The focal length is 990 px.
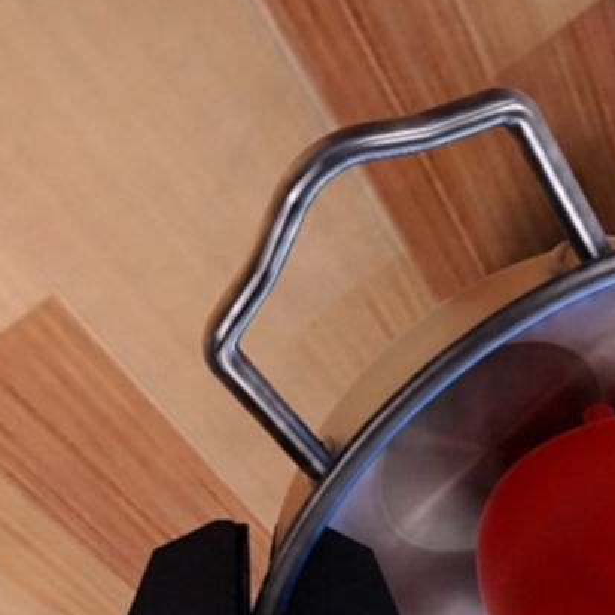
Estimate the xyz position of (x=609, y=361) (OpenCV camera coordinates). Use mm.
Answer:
(43, 8, 144)

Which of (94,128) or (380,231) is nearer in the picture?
(94,128)

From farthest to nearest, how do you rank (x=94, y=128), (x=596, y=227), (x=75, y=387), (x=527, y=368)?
(x=75, y=387), (x=94, y=128), (x=527, y=368), (x=596, y=227)

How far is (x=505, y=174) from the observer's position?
20.4 cm

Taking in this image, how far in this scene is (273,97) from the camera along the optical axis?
0.176 meters

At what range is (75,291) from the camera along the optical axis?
0.178m

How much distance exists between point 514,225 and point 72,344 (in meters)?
0.095

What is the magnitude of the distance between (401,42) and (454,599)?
3.83 inches

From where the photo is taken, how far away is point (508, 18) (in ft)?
0.616

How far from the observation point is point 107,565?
21.1cm

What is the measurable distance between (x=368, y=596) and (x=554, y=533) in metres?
0.028

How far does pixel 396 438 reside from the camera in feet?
0.448

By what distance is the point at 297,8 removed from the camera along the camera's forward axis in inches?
6.71

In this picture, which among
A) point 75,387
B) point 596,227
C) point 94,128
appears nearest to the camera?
point 596,227

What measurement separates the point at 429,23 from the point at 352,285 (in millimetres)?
53

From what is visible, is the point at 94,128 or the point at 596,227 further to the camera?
the point at 94,128

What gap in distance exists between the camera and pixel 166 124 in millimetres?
171

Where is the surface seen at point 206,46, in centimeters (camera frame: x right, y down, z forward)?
(-1.7, -4.4, 16.7)

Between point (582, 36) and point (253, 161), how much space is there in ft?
0.231

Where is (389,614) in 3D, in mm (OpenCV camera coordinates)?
(8, 32, 102)

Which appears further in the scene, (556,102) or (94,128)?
(556,102)

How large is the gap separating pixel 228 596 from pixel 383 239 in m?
0.108

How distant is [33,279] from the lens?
0.571 feet
